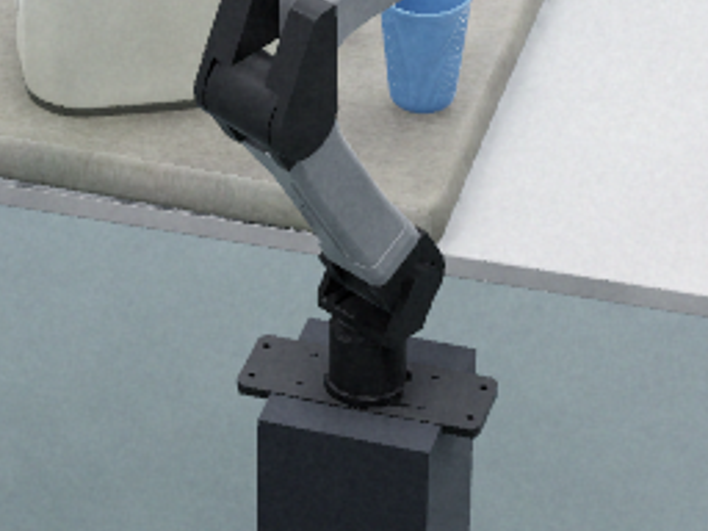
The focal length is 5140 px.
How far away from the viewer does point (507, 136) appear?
14.532 feet

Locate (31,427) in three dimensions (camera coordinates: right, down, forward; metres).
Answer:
(-0.332, 0.167, 5.302)

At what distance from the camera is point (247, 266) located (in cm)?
553.0

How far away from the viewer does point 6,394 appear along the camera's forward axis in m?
5.35

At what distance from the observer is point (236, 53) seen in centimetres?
378.8

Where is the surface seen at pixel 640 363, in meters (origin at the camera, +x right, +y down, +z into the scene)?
(0.301, 0.103, 5.403)

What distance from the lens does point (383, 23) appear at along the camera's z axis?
4.33 m

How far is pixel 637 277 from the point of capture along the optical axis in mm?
4268

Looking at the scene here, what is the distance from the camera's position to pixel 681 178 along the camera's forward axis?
4.38 meters

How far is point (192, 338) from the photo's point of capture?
17.803ft

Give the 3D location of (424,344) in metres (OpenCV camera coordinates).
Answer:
(0.057, 0.063, 4.120)

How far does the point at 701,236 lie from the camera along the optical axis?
169.95 inches

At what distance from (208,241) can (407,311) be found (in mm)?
1580
